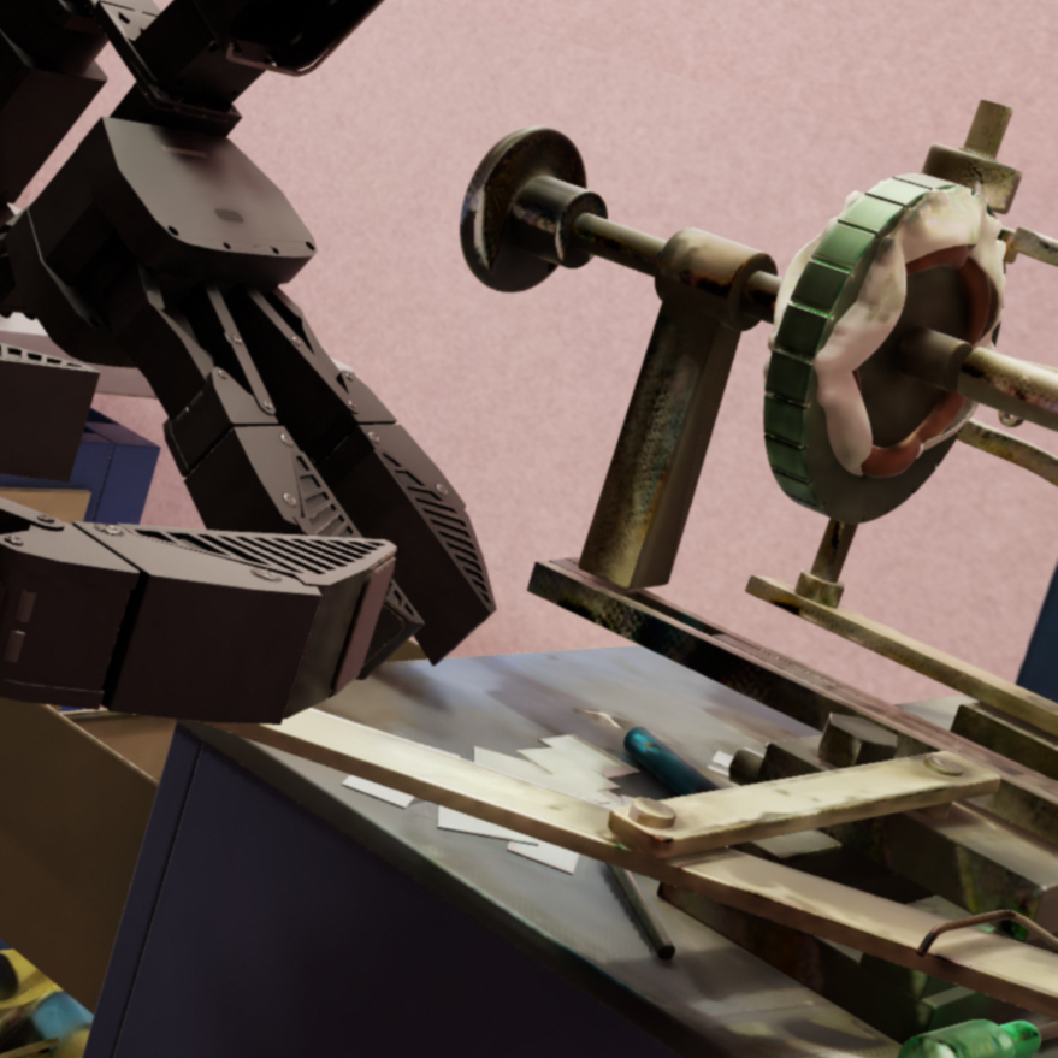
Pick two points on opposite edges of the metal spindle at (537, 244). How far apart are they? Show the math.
Real span ≈ 4.5 cm
Edge pixels: (492, 288), (593, 192)
Apparent span = √((593 - 492)² + (288 - 192)²) = 139 px
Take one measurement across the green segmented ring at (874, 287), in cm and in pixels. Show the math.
Real span ≈ 9.9 cm
Edge pixels: (847, 523), (916, 173)
Apparent span = √((916 - 847)² + (523 - 173)²) = 357 px
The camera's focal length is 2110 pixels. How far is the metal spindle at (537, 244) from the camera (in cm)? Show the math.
Depth = focal length × real span / apparent span = 2110 × 4.5 / 139 = 68.3 cm
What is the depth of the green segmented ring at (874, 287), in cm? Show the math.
Depth = focal length × real span / apparent span = 2110 × 9.9 / 357 = 58.5 cm
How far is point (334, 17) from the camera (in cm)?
67.2
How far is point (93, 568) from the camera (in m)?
0.336
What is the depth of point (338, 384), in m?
0.662
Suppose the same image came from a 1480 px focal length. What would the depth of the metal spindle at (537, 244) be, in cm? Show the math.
Depth = focal length × real span / apparent span = 1480 × 4.5 / 139 = 47.9 cm
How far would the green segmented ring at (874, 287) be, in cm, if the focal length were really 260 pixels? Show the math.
Depth = focal length × real span / apparent span = 260 × 9.9 / 357 = 7.2 cm
